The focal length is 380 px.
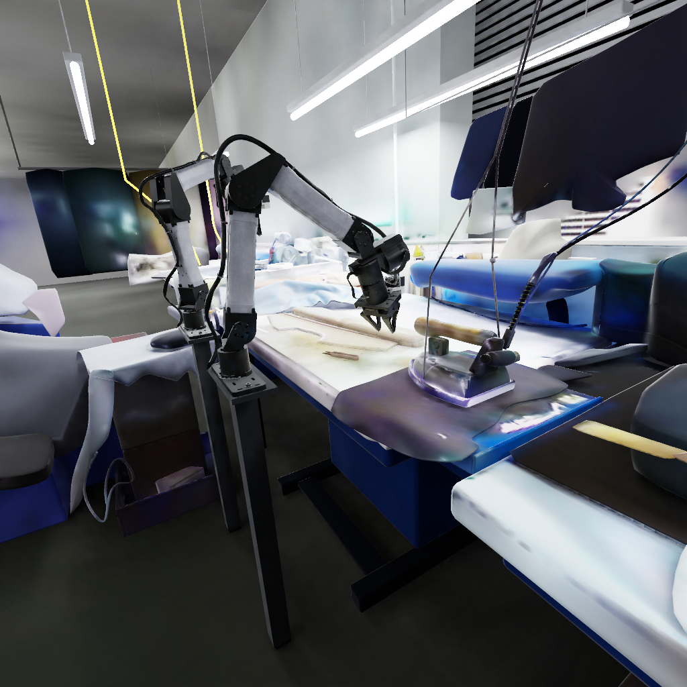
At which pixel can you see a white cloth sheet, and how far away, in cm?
(126,354), 151.1 cm

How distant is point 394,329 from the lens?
97.0cm

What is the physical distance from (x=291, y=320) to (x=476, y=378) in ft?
2.648

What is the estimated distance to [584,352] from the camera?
88.8cm

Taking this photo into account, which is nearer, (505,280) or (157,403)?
(505,280)

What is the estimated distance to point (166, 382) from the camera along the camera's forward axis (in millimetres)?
1557

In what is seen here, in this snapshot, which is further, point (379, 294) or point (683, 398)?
point (379, 294)

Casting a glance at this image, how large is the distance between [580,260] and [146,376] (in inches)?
61.36

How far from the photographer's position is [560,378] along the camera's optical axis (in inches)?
30.26

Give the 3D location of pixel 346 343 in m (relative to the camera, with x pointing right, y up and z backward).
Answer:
(0.008, 0.001, -1.051)

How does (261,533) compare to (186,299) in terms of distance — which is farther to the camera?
(186,299)

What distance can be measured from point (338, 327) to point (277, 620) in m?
0.836

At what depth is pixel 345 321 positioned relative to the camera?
121.0 centimetres

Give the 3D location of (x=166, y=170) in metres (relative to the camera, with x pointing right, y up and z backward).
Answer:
(-0.507, 0.496, -1.096)

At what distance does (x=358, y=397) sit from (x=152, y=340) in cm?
114.8

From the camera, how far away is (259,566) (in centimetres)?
97.2

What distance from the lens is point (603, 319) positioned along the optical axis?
97.9 centimetres

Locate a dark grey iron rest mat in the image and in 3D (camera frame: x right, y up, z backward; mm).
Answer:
[386,421], at (72, -131, -638)

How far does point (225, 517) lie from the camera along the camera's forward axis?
145.0 centimetres
